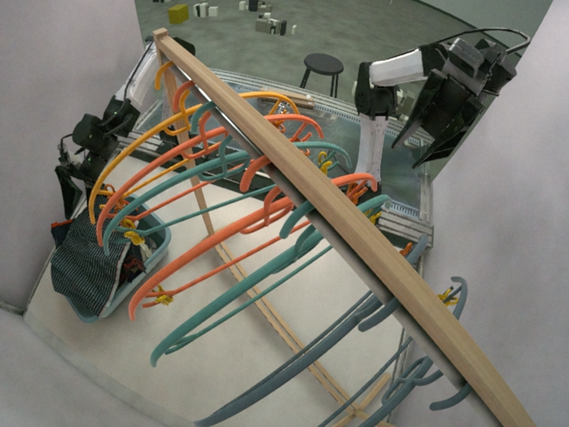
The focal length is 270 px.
The distance from the camera to the point at (373,281) is 16 centimetres.
distance from the teal hanger at (314,236) to the grey blue hanger at (259,389) is roughly 14 centimetres
Going straight from the orange hanger at (196,250) to the wooden clothes rack at (307,177) covers 14 centimetres.
When the grey blue hanger at (259,389) and the wooden clothes rack at (307,177) are compared by distance to the camera, the closer is the wooden clothes rack.
The orange hanger at (196,250) lies at roughly 24 centimetres from the camera.
